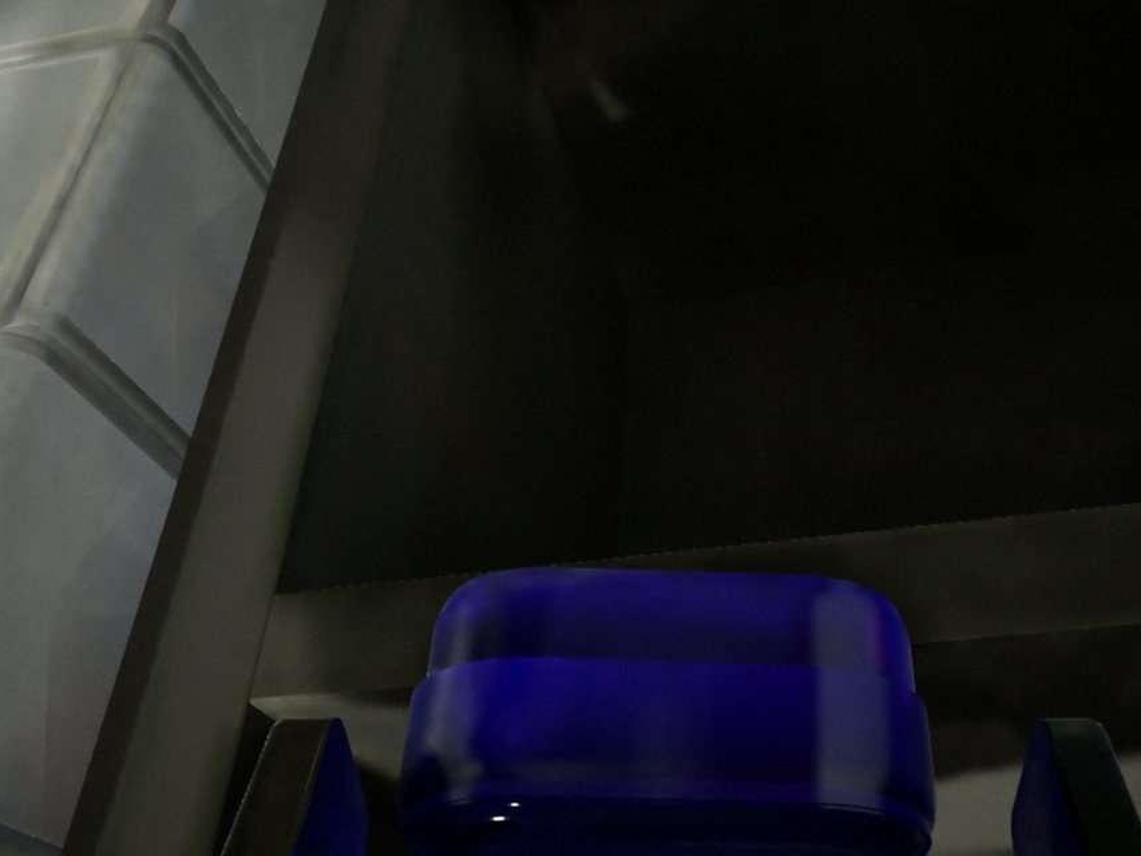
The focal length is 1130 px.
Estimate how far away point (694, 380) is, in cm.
44.9
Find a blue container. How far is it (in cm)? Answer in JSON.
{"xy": [619, 626], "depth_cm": 13.2}
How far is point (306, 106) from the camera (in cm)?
26.5
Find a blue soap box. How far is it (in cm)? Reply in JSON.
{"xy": [796, 713], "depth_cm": 12.7}
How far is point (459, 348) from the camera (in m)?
0.283
